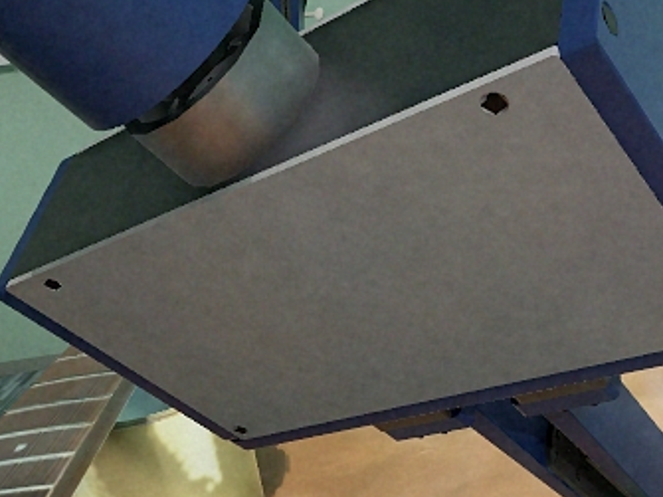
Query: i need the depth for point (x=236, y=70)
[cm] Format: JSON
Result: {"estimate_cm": 16.2}
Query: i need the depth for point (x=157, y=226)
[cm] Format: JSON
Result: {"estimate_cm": 18.3}
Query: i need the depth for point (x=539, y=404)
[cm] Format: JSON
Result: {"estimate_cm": 21.2}
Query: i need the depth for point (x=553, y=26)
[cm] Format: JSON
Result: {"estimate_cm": 13.2}
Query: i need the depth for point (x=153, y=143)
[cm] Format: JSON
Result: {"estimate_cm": 17.2}
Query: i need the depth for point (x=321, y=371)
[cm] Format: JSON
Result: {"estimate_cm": 21.5}
